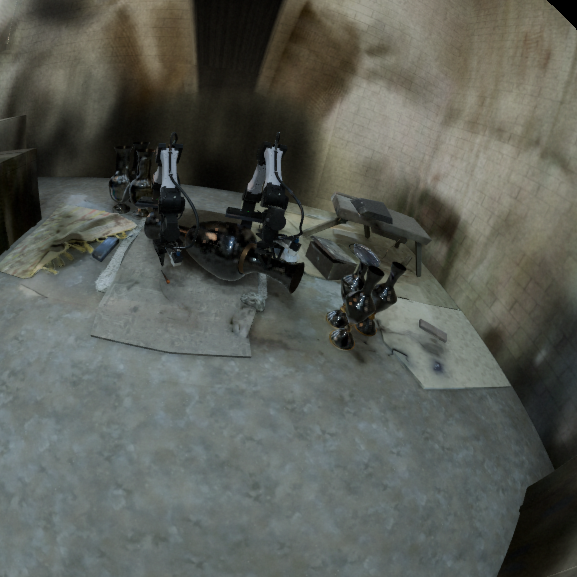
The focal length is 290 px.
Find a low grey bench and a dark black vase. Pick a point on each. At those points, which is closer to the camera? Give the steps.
Low grey bench: pixel (384, 227), depth ~ 145.5 cm
Dark black vase: pixel (226, 253), depth ~ 100.2 cm
Comparison: 100.2 < 145.5
Closer to the camera: dark black vase
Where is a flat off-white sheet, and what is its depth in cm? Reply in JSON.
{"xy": [471, 356], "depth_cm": 116.9}
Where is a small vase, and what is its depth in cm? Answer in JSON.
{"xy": [355, 299], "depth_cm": 90.4}
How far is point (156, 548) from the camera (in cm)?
40.8
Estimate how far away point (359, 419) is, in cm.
79.1
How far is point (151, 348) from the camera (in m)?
0.803
